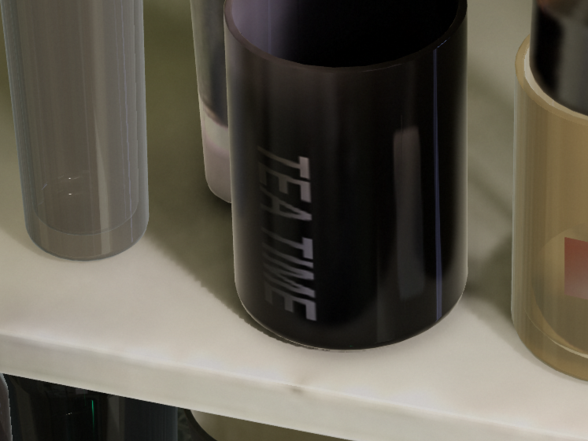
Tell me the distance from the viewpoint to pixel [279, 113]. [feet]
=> 3.8 ft.
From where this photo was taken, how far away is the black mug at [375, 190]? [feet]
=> 3.8 ft.
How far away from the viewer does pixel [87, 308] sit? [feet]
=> 4.0 ft.
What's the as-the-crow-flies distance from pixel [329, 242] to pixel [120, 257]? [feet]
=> 0.3 ft.
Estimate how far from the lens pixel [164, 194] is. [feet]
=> 4.2 ft.
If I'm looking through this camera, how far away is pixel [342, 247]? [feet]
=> 3.9 ft.
